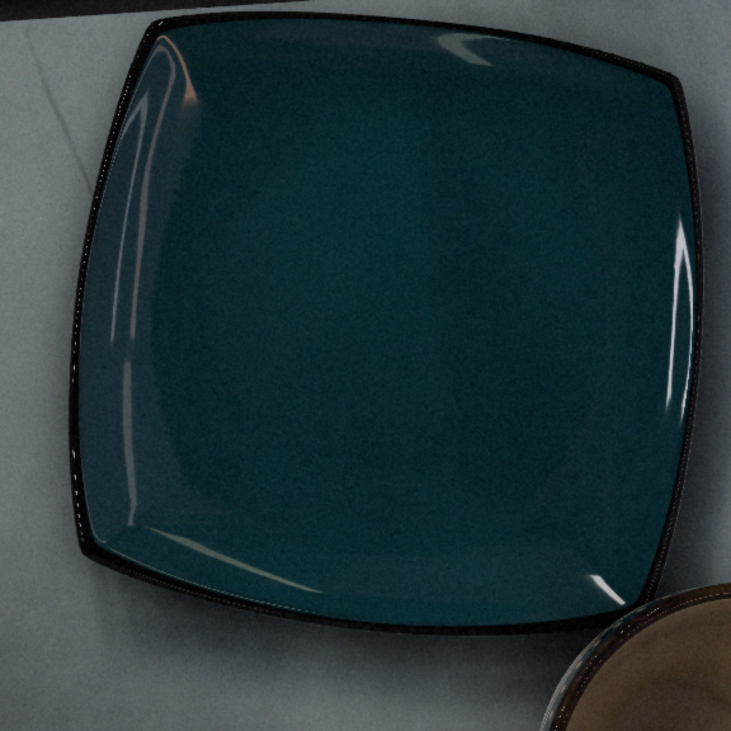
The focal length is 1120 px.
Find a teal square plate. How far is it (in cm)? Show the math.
Location: (263, 344)
Opposite edges: (76, 293), (700, 356)
Apparent size = √((700 - 76)² + (356 - 293)²) = 627 px
Actual size ≈ 19.0 cm
Depth = focal length × actual size / apparent size = 1120 × 19.0 / 627 = 33.9 cm
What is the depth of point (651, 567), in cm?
32.4
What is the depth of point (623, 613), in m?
0.32
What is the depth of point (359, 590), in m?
0.33
